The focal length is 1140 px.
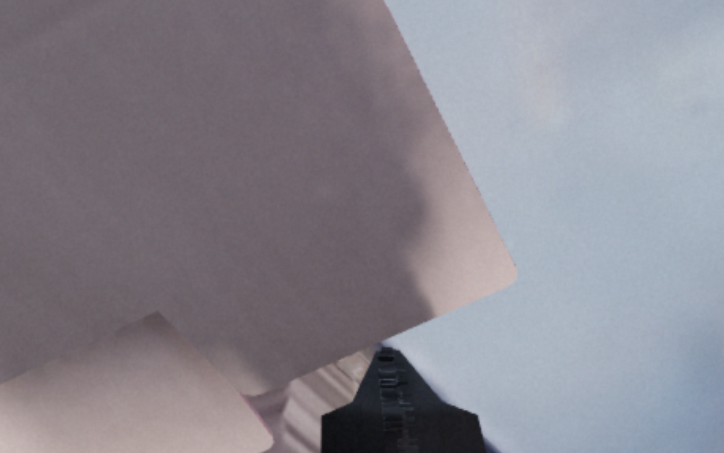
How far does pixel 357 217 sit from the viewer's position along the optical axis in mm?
161

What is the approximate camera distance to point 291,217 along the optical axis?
15.9 centimetres

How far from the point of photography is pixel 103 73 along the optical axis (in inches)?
5.43

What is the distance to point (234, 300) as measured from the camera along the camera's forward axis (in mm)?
169

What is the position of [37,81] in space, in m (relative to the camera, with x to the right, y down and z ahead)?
(-0.039, -0.017, 0.137)

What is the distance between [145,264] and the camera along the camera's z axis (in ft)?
0.527

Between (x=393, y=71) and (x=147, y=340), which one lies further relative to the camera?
(x=147, y=340)

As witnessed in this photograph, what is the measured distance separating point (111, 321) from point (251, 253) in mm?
24

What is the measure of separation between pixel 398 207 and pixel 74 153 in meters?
0.045

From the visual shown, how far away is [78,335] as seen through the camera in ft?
0.551

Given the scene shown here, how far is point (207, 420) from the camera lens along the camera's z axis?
0.192 m

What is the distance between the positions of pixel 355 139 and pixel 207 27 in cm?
2.6

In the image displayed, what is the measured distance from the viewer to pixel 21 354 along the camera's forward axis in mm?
168

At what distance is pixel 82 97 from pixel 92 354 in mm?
52

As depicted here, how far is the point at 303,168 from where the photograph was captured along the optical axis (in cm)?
15.4

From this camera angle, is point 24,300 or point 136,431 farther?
point 136,431

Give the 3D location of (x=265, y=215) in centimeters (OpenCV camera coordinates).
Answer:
(-1.3, -0.2, 15.8)

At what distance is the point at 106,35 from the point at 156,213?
2.9cm

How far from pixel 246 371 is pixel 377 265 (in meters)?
0.029

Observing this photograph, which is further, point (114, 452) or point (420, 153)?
point (114, 452)

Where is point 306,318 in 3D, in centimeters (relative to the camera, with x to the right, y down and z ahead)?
(-0.8, 1.4, 17.4)
